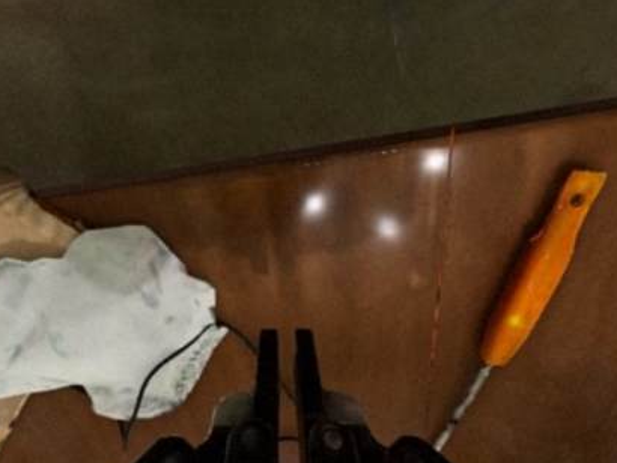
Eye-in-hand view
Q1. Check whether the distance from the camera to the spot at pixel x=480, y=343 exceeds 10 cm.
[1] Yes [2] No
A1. [1] Yes

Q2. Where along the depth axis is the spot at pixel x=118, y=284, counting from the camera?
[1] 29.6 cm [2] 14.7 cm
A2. [2] 14.7 cm

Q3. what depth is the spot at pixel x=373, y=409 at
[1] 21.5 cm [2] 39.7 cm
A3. [1] 21.5 cm

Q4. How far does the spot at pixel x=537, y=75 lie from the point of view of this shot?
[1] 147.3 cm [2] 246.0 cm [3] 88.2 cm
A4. [3] 88.2 cm

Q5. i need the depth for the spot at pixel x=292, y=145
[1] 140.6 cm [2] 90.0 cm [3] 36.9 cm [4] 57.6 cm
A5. [2] 90.0 cm

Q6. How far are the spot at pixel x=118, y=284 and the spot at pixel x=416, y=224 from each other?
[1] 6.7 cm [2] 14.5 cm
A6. [2] 14.5 cm

